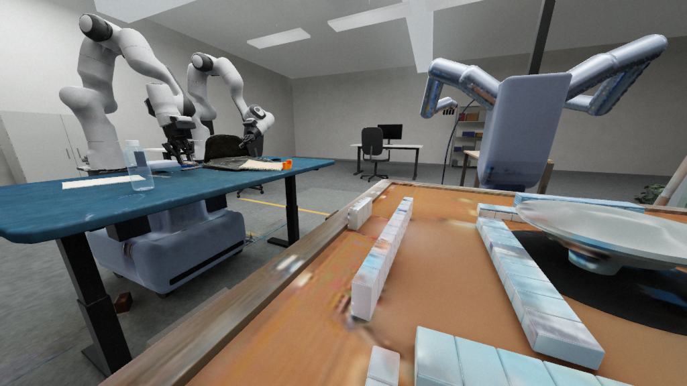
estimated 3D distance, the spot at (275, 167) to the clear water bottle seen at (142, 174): 52.9 centimetres.
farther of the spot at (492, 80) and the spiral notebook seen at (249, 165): The spiral notebook seen at (249, 165).
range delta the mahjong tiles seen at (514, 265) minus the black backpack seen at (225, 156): -96.5 centimetres.
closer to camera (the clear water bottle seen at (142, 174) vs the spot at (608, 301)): The spot at (608, 301).
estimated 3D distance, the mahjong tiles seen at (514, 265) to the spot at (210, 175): 109.9 centimetres.
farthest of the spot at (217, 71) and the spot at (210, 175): The spot at (217, 71).
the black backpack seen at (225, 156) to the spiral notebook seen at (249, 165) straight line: 27.1 centimetres.
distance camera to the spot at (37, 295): 127.1 centimetres.
